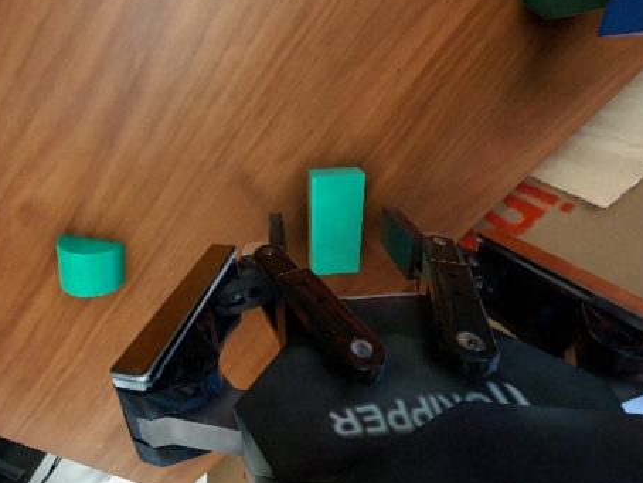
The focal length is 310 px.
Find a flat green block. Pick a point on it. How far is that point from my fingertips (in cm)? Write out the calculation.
Where the fingertips would meet: at (330, 223), depth ≈ 17.0 cm
Flat green block: at (332, 217), depth ≈ 16.7 cm
Forward = object depth - fingertip depth = 16.7 - 17.0 = -0.3 cm
Right of the fingertips ≈ 0.1 cm
Down from the fingertips ≈ -0.3 cm
Distance = √(forward² + right² + down²) = √((-0.3)² + 0.1² + (-0.3)²) = 0.4 cm
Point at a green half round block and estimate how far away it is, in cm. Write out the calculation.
Position in the image: (77, 265)
Edges: (90, 237), (90, 297)
Span in the image = 297 - 237 = 60 px
True span ≈ 3.4 cm
Distance = focal length · true span / span in the image = 310 · 3.4 / 60 = 17.6 cm
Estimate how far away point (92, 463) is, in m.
0.27
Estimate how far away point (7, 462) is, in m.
0.83
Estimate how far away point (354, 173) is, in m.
0.16
